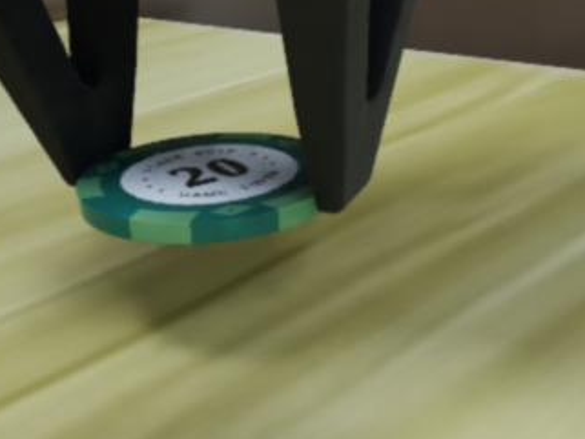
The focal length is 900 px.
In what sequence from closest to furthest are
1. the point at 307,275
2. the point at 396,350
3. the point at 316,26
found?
the point at 316,26, the point at 396,350, the point at 307,275

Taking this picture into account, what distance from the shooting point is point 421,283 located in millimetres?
150

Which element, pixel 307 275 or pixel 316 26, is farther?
pixel 307 275

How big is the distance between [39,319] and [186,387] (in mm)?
35

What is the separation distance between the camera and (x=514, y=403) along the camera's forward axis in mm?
117

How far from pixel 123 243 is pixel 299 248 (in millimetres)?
35

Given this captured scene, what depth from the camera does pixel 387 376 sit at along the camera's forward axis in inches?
4.90

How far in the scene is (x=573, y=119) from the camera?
23.2 centimetres

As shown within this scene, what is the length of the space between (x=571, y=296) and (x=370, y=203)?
2.11 inches

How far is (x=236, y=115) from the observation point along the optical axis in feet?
0.83

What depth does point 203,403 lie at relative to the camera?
0.12 meters

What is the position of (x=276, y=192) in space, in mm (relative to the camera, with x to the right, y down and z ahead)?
(-2, -4, 127)

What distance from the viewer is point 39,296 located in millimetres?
154

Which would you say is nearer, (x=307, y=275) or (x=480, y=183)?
(x=307, y=275)

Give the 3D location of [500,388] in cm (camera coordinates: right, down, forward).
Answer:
(2.8, 2.3, 12.0)

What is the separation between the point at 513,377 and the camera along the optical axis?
0.12 meters

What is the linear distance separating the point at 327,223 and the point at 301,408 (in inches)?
2.52
